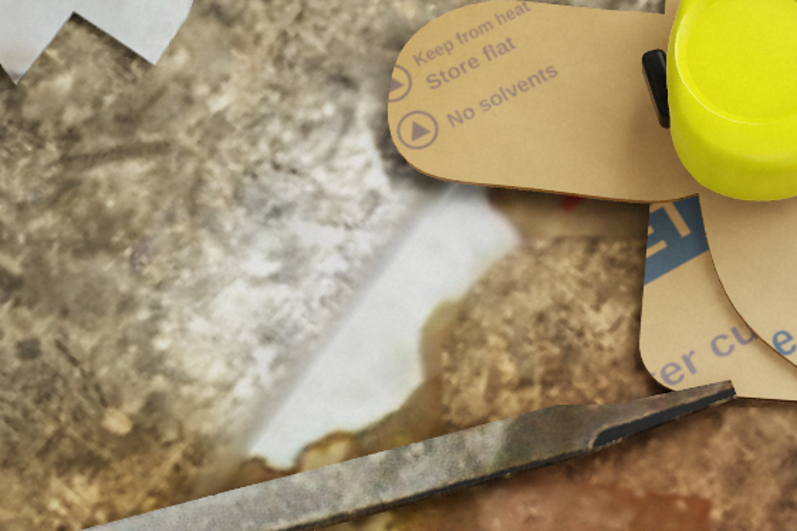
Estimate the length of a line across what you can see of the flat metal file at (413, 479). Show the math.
Physical size: about 2.1 cm
Opposite edges: (404, 446), (419, 502)
Size in pixels = sqrt((419 - 404)^2 + (502 - 446)^2) = 58 px
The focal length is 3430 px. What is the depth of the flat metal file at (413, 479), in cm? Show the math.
Distance from the camera = focal length * physical size / size in pixels = 3430 * 2.1 / 58 = 124.2 cm
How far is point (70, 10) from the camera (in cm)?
125.8
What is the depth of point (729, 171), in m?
1.182
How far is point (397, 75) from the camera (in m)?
1.236
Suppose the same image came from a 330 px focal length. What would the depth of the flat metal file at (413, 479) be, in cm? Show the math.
Distance from the camera = focal length * physical size / size in pixels = 330 * 2.1 / 58 = 11.9 cm
